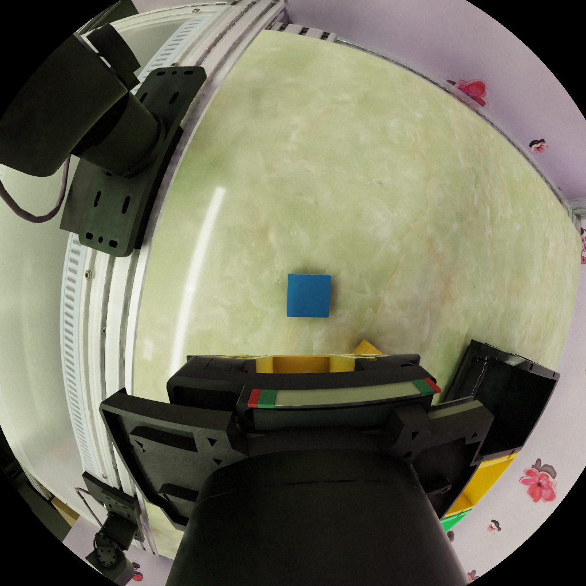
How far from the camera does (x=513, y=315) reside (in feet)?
0.701

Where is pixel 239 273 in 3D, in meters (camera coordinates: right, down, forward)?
(-0.045, -0.016, 0.192)

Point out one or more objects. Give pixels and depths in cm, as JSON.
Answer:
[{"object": "small blue toy brick", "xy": [312, 301], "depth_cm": 17.3}]

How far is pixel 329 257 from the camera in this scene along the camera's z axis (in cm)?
19.4

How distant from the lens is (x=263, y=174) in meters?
0.182

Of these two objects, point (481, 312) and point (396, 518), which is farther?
point (481, 312)

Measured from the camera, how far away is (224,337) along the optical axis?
19.8cm

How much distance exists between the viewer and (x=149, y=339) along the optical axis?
194 mm

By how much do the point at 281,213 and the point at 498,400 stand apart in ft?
1.278

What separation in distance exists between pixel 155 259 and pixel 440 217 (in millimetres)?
276

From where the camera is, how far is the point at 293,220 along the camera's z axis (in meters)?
0.189

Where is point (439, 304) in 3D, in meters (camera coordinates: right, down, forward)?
(0.148, 0.012, 0.204)

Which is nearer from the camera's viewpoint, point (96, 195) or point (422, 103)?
point (96, 195)

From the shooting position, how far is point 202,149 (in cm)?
17.6

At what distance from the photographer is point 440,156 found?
186 millimetres

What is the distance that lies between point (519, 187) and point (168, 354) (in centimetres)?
48.3

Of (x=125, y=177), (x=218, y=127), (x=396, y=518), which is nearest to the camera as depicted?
(x=396, y=518)

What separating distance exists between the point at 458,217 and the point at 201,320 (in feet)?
0.902
